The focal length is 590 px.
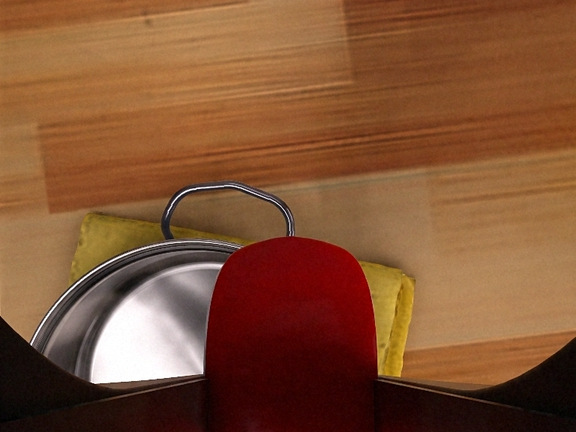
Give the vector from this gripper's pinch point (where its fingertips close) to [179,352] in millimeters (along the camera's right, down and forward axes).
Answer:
(-35, 8, 70)

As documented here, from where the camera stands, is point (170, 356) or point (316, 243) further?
point (170, 356)

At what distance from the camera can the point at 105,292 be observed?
0.603ft

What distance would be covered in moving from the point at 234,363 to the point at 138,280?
9.7 centimetres

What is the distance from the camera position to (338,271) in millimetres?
108

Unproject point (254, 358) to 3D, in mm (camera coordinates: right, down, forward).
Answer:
(-6, 24, 100)

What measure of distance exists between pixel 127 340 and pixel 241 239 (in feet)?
0.160

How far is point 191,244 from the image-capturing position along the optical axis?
0.162 m

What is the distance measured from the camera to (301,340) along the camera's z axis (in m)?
0.100

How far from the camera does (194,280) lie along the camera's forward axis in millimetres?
190

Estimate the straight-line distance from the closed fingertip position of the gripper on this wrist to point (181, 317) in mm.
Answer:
78

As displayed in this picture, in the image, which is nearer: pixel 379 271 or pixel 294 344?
pixel 294 344

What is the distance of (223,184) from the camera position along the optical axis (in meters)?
0.162

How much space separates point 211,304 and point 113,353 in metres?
0.100

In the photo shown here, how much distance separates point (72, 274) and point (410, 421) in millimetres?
144

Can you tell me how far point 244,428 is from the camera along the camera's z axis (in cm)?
10.0

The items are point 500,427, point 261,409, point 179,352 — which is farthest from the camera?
point 179,352

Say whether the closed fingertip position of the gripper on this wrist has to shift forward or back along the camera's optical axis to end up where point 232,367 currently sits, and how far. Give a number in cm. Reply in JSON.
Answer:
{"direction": "back", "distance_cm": 2.0}

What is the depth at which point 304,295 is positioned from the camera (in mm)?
104

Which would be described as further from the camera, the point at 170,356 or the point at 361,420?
the point at 170,356

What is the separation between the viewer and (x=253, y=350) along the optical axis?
0.100m

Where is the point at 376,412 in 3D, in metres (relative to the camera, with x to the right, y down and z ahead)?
(0.015, 0.033, 0.099)

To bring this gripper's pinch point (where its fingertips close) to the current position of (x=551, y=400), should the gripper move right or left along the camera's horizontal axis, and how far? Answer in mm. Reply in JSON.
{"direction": "right", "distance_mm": 18}

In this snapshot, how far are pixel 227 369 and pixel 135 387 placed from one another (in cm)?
3.8

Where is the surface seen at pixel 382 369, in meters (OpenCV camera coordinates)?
(0.031, 0.050, 0.194)

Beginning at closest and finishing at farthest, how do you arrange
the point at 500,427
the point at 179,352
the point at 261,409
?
the point at 500,427 < the point at 261,409 < the point at 179,352
